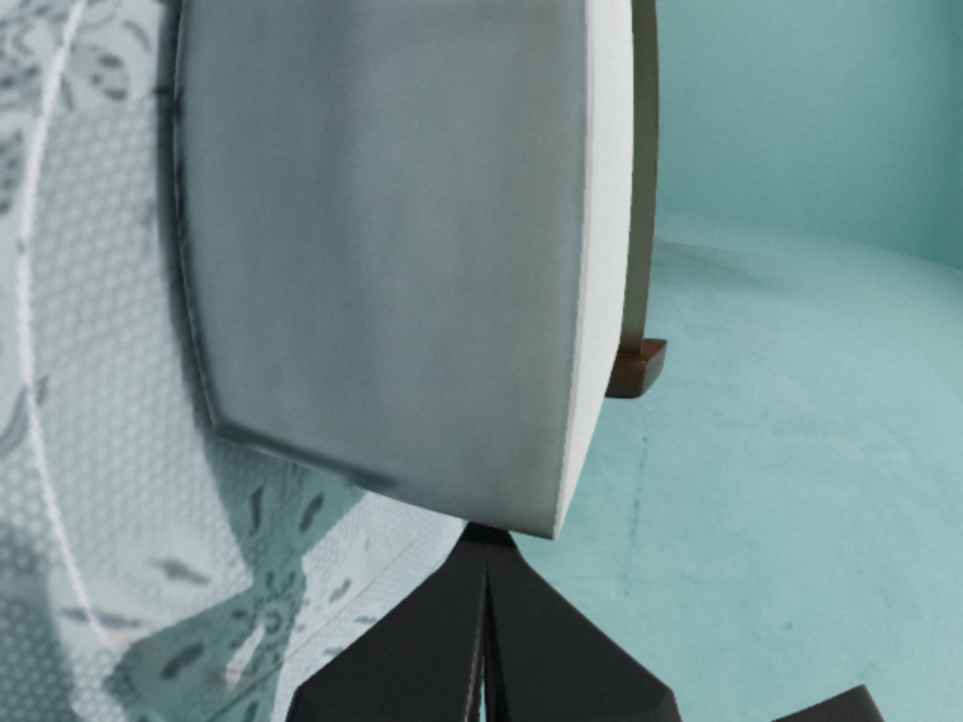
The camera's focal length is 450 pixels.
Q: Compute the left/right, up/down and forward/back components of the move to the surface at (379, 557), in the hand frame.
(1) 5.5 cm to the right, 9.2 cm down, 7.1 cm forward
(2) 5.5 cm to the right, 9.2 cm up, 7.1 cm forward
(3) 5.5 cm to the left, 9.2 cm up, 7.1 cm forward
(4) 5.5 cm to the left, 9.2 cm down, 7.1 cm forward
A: (4) 5.5 cm to the left, 9.2 cm down, 7.1 cm forward
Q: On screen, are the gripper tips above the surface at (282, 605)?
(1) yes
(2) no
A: (1) yes
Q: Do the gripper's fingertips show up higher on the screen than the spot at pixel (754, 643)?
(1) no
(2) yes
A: (2) yes
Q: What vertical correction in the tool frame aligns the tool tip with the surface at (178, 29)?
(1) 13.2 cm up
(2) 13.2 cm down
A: (1) 13.2 cm up
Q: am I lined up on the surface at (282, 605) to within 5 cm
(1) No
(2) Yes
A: (1) No
